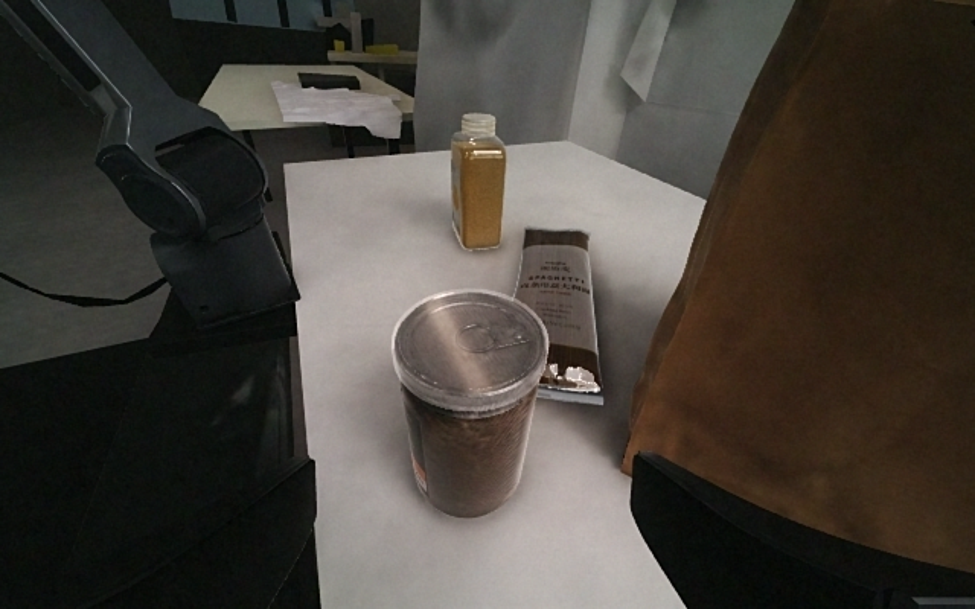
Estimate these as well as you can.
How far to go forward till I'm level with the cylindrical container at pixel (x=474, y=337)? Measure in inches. 2.4 in forward.
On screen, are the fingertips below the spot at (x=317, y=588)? Nope.
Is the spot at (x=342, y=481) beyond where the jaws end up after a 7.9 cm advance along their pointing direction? yep
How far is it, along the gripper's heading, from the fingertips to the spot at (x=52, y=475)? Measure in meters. Something like 0.181 m.
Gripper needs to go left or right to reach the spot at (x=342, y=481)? For the spot at (x=342, y=481), it's left.
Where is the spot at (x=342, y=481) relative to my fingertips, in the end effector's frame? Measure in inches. It's 3.4 in to the left, 3.0 in down and 4.7 in forward.
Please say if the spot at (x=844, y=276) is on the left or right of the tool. Right, judging by the image.
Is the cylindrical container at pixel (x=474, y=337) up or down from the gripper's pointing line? Move the gripper up.
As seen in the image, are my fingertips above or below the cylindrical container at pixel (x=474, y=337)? The fingertips appear below the cylindrical container at pixel (x=474, y=337) in the image.
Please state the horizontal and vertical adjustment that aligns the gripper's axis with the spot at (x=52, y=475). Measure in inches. Aligning the claw with the spot at (x=52, y=475) in the gripper's frame takes 13.4 in to the left and 4.1 in down.
